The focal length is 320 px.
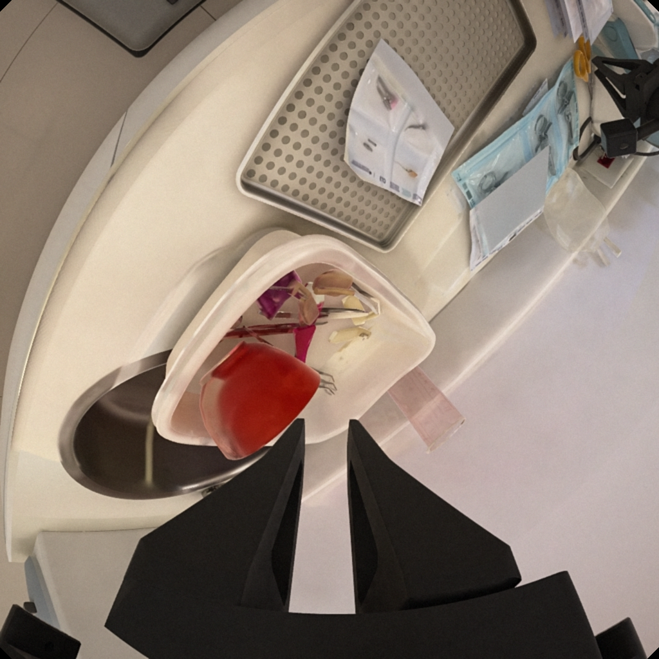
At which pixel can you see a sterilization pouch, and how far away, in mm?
[519,203], 359 mm

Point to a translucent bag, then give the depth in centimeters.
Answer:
(572,211), 39.2 centimeters

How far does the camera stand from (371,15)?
0.132m

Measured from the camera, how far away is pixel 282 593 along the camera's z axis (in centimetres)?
6.7

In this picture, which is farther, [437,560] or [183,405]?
[183,405]

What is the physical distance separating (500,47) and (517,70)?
1.22 inches

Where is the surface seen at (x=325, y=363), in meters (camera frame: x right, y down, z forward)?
(-0.005, 0.042, 0.392)

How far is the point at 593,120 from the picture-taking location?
1.079 ft

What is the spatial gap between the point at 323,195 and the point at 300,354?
164mm

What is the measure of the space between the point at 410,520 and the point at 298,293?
0.200 metres

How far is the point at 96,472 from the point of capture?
1.097 feet

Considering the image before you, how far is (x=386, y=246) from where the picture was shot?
29.6 centimetres

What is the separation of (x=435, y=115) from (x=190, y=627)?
31.0 cm

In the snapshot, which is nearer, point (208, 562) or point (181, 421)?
point (208, 562)

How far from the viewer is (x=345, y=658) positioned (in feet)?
0.078

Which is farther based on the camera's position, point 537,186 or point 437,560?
point 537,186

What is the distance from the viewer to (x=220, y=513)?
4.8 centimetres

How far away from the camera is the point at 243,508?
50mm

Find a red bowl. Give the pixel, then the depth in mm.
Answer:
(267, 383), 232 mm

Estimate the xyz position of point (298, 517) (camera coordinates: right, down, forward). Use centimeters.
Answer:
(-1.0, 6.1, 9.0)

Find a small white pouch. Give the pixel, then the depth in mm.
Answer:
[378,145], 203 mm

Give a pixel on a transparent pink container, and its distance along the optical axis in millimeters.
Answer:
(412, 386), 412 millimeters
